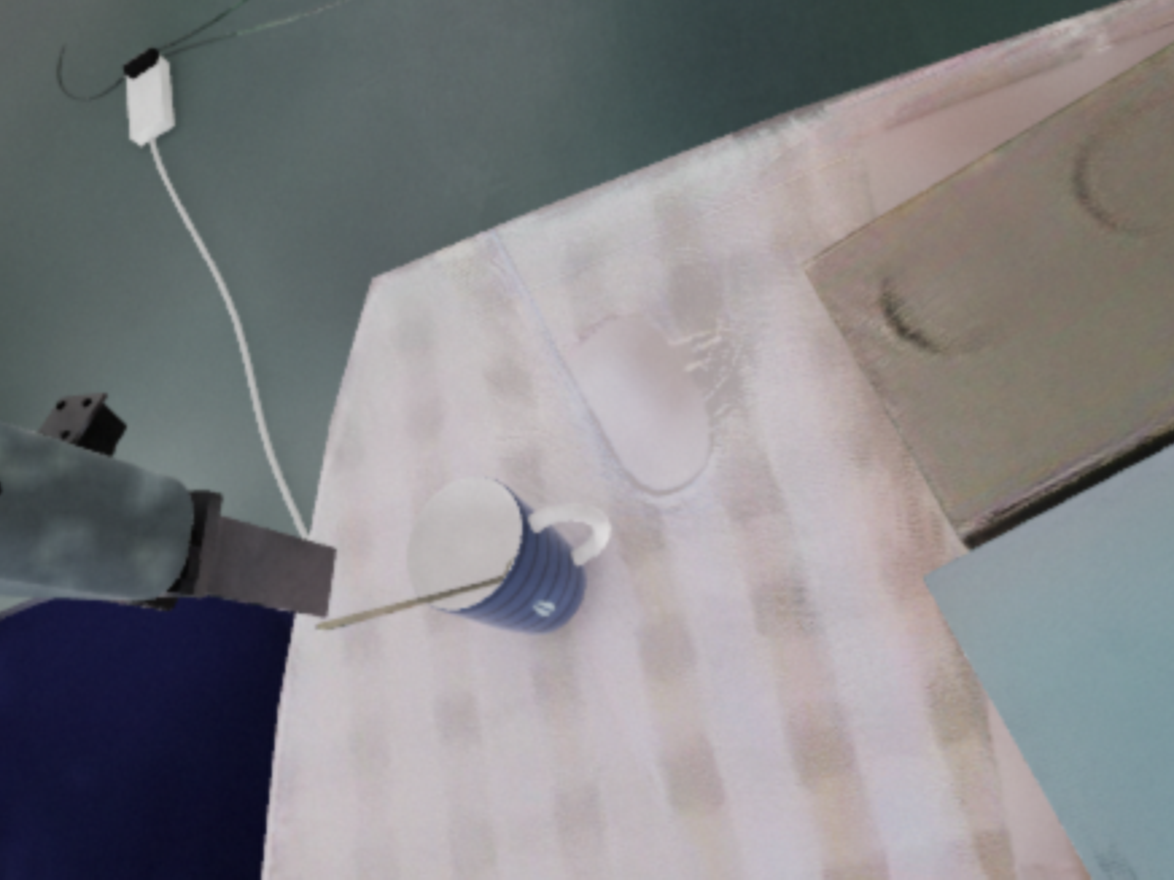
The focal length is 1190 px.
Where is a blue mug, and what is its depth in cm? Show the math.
Pixel: (472, 509)
Endpoints: (412, 530), (586, 579)
Apparent span = sqrt((586 - 412)^2 + (579 - 530)^2) = 181 px
Physical span ≈ 10.7 cm
Distance = focal length * physical span / apparent span = 1190 * 10.7 / 181 = 70.3 cm
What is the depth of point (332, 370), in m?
2.09
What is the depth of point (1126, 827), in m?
0.47
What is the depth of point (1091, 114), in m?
0.61
